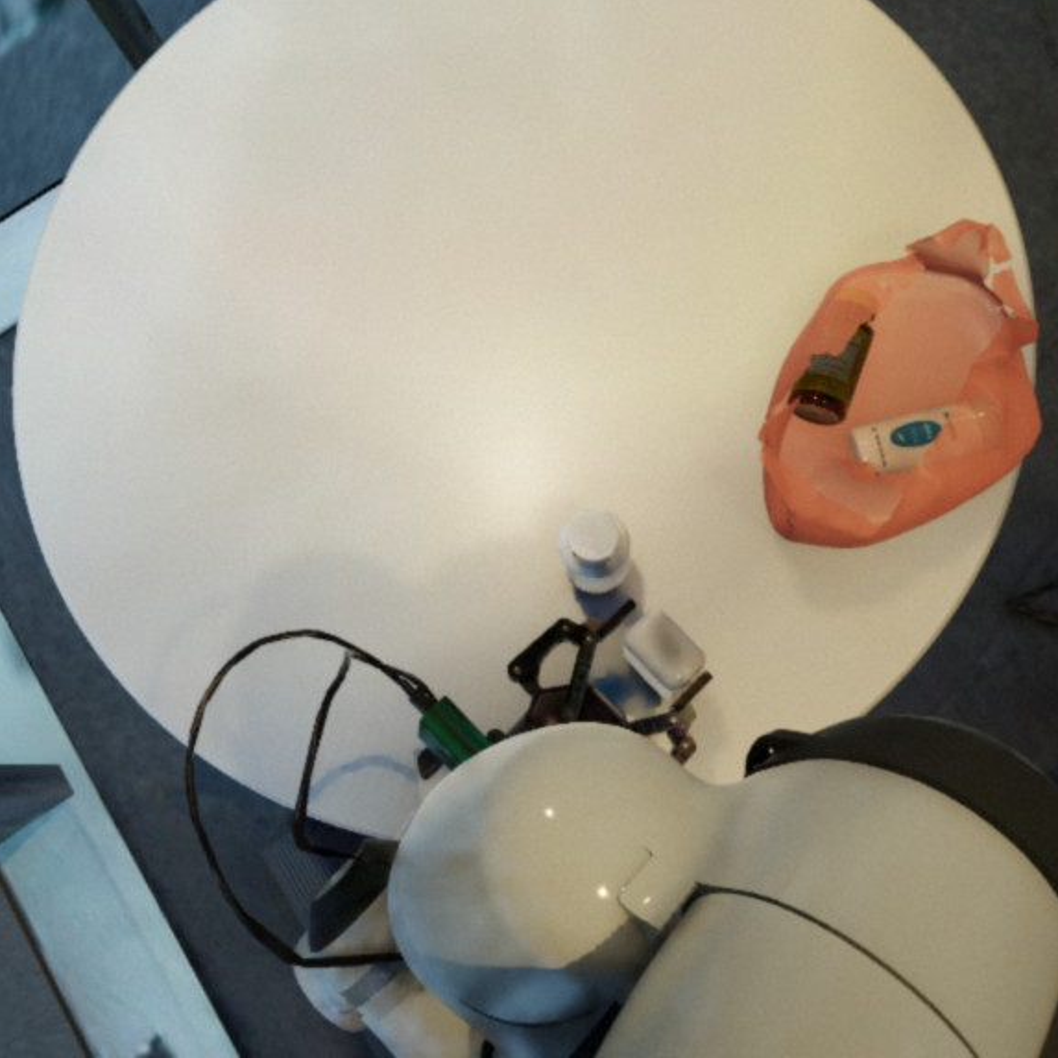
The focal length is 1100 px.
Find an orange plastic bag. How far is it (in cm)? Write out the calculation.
Pixel: (988, 392)
Opposite edges: (840, 278), (948, 512)
Span in pixels = √((948 - 840)² + (512 - 278)²) = 258 px
True span ≈ 19.6 cm
Depth = focal length × true span / span in pixels = 1100 × 19.6 / 258 = 83.6 cm
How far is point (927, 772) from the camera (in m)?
0.352
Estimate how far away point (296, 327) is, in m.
1.000
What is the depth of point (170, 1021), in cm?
189.1
